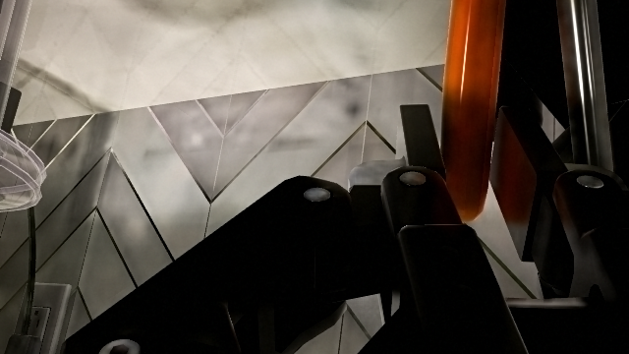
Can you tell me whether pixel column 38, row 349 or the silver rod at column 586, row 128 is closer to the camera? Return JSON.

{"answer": "silver rod at column 586, row 128"}

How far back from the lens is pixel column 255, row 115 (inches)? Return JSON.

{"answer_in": 24.4}

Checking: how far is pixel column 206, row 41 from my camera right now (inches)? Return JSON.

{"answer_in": 21.7}

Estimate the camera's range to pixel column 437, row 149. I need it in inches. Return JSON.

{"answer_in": 5.6}

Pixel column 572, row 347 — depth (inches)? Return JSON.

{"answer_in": 3.6}

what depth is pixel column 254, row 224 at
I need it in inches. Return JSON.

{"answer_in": 4.4}

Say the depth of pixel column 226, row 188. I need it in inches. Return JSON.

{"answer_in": 23.9}

